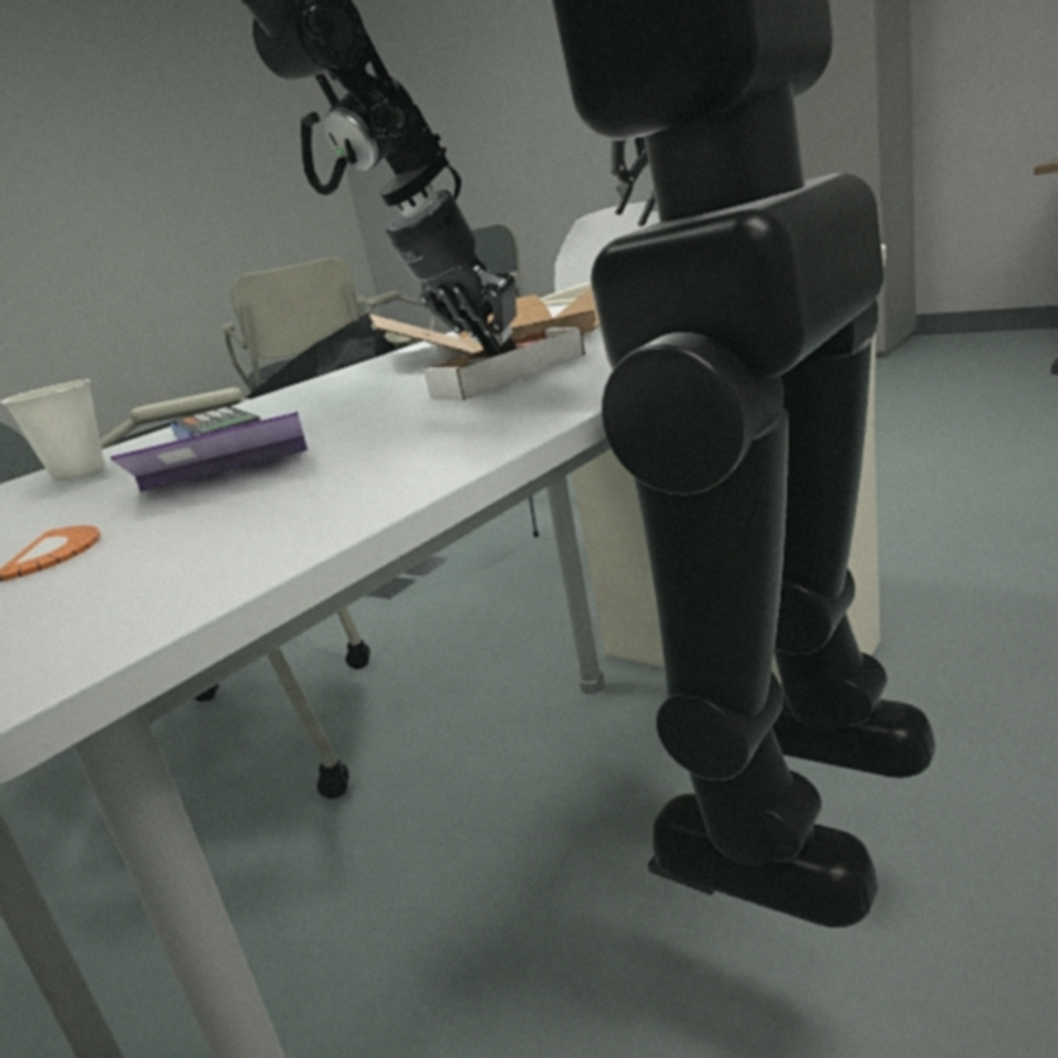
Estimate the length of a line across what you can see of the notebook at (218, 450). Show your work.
Real span ≈ 14.9 cm
Edges: (130, 472), (302, 431)
Apparent span = √((302 − 130)² + (472 − 431)²) = 177 px
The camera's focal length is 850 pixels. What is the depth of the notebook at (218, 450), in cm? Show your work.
Distance = focal length × real span ÷ apparent span = 850 × 14.9 ÷ 177 = 71.6 cm
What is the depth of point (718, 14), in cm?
57.8
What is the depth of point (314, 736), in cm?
148.5
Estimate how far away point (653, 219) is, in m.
2.458
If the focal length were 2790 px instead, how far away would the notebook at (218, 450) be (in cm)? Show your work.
Distance = focal length × real span ÷ apparent span = 2790 × 14.9 ÷ 177 = 234.9 cm
